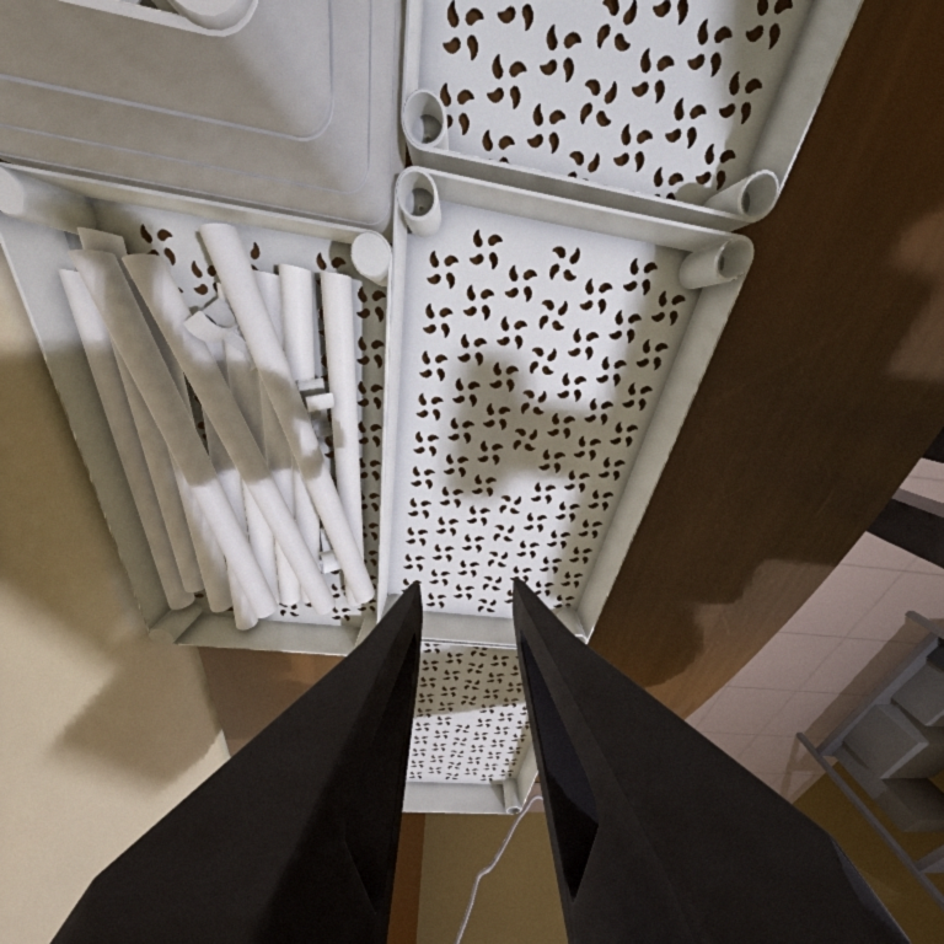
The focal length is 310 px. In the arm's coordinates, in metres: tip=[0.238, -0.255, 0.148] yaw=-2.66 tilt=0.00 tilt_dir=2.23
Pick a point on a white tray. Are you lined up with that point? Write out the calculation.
White tray: pixel (813, 27)
Where the gripper would land: (463, 447)
Gap right in the image: about 0.184 m
Gap up in the image: about 0.218 m
Image right, in the arm's axes = (cos(yaw), sin(yaw)) = (cos(-2.66), sin(-2.66)) = (-0.886, -0.463)
Image up, in the arm's axes = (-sin(yaw), cos(yaw)) = (0.463, -0.886)
Move = gap right * image right + gap up * image up = 0.184 * (-0.886, -0.463) + 0.218 * (0.463, -0.886) = (-0.062, -0.278) m
Target = tip + move = (0.238, -0.255) + (-0.062, -0.278) = (0.176, -0.533) m
Distance to move = sqrt((-0.062)^2 + (-0.278)^2) = 0.285 m
Lined up (within 0.02 m)? 0.285 >= 0.02, so no
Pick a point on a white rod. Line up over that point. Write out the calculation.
White rod: pixel (344, 546)
Where the gripper would land: (463, 447)
Gap right in the image: about -0.095 m
Gap up in the image: about -0.067 m
Image right, in the arm's axes = (cos(yaw), sin(yaw)) = (cos(-2.66), sin(-2.66)) = (-0.886, -0.463)
Image up, in the arm's axes = (-sin(yaw), cos(yaw)) = (0.463, -0.886)
Move = gap right * image right + gap up * image up = -0.095 * (-0.886, -0.463) + (-0.067) * (0.463, -0.886) = (0.053, 0.103) m
Target = tip + move = (0.238, -0.255) + (0.053, 0.103) = (0.291, -0.152) m
Distance to move = sqrt(0.053^2 + 0.103^2) = 0.116 m
Already lined up (within 0.02 m)? 0.116 >= 0.02, so no
